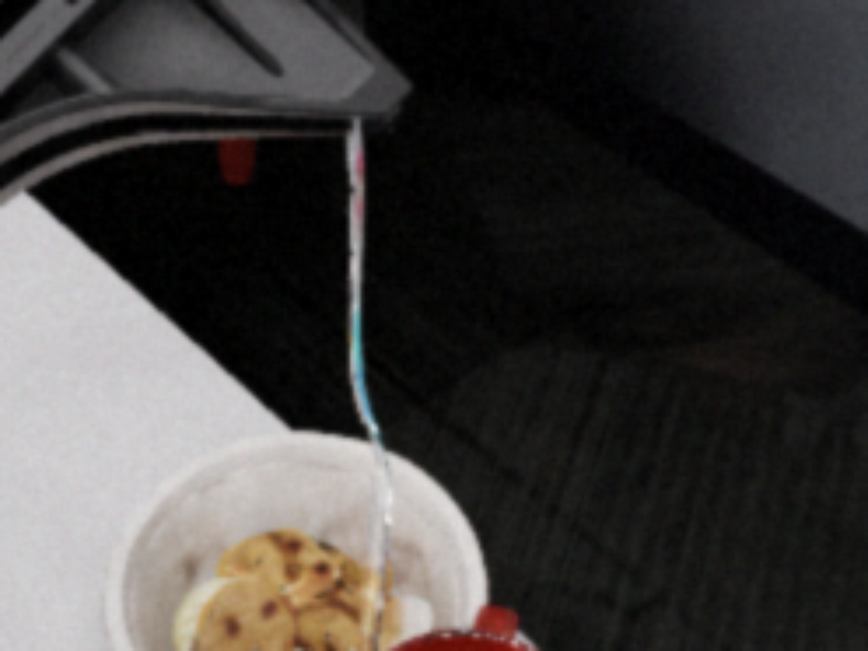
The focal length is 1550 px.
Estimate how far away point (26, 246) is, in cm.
87.0
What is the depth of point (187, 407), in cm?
77.6
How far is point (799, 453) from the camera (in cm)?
171.2
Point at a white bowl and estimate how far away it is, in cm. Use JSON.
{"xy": [145, 572], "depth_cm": 64.5}
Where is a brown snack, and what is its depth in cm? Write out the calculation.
Location: (215, 645)
Endpoints: (192, 637), (296, 637)
Span in pixels = 296 − 192 = 104 px
Physical span ≈ 4.4 cm
Distance = focal length × physical span / span in pixels = 1550 × 4.4 / 104 = 65.6 cm
